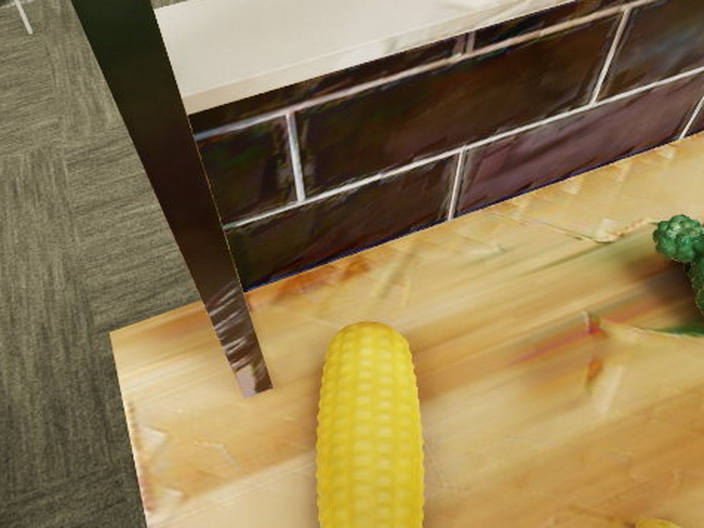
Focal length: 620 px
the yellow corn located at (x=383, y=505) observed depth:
0.190 metres.
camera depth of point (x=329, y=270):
0.271 metres.
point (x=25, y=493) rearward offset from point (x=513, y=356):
0.516 metres.
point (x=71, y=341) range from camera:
0.874 metres.
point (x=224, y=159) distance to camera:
0.198 metres.
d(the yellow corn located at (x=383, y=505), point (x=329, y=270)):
0.108 metres.
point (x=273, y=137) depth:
0.198 metres.
